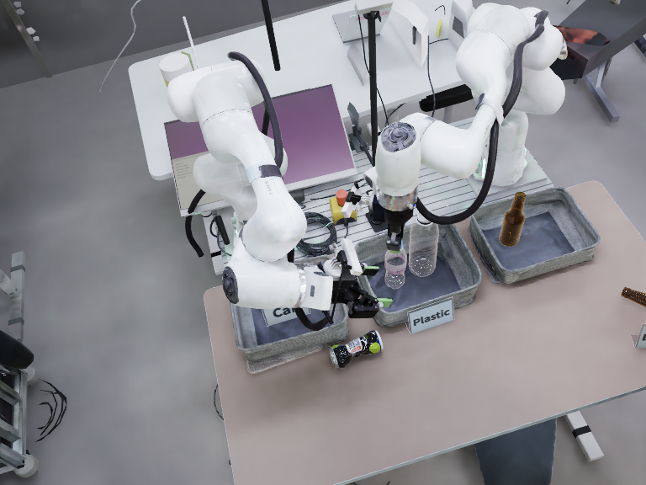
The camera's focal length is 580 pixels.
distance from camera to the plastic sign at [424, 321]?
1.48 m.

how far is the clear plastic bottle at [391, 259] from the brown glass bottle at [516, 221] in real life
0.37 m.

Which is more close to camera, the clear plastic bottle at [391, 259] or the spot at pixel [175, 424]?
The clear plastic bottle at [391, 259].

